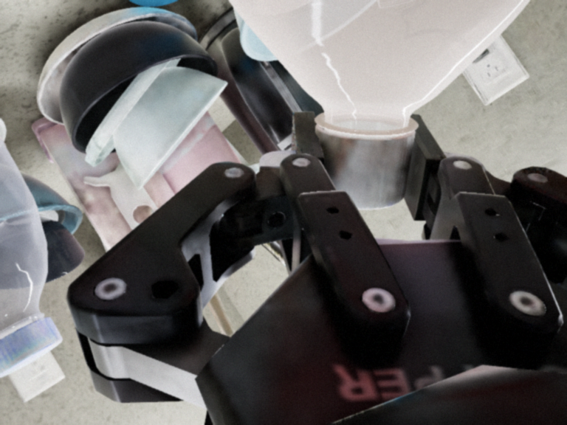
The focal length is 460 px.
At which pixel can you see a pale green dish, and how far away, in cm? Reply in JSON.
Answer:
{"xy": [123, 105], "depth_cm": 40.1}

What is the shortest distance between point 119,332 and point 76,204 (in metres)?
0.864

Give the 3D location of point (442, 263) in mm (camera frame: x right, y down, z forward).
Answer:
(33, 11, 96)

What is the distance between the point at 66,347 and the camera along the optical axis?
78.5 cm

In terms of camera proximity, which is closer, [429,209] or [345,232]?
[345,232]

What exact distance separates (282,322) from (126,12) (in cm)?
40.8

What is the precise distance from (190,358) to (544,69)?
0.749m

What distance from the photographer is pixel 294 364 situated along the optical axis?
74mm

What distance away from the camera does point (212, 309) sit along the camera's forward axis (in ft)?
1.950

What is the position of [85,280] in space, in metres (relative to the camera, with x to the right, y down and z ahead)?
(-0.036, 0.013, 0.085)

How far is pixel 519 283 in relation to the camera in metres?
0.082

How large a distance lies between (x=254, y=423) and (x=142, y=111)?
408 mm

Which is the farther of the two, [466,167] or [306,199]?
[466,167]

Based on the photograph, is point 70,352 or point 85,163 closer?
point 85,163

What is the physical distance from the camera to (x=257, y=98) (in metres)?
0.482

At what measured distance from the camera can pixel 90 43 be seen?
0.420m

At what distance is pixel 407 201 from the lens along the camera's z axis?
0.504 feet

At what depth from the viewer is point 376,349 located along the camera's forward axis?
0.251 feet
